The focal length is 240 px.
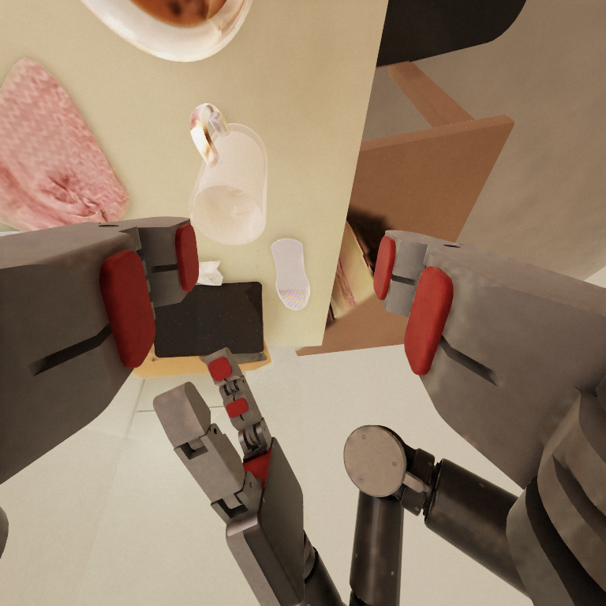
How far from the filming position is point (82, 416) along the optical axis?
0.176ft

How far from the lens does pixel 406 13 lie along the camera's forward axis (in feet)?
1.831

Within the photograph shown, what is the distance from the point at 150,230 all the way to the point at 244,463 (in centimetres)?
35.4

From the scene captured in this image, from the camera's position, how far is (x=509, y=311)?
4.6cm

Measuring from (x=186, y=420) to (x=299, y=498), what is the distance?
0.254m

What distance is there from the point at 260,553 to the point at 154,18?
501 millimetres

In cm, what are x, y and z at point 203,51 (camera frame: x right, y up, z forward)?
(-8.1, 20.6, 19.8)

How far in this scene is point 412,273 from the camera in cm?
10.7

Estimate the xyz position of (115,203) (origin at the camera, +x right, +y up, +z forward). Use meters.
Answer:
(-0.285, 0.151, 0.369)

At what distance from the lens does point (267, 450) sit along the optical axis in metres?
0.343

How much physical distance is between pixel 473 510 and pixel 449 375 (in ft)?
1.062

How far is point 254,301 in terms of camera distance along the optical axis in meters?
0.562

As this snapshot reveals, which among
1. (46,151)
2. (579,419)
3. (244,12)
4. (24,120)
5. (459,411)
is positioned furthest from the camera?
(46,151)

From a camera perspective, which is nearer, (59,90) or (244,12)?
(244,12)

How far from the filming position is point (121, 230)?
3.00 inches

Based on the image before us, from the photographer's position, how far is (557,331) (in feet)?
0.133

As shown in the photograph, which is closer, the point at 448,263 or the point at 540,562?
the point at 540,562
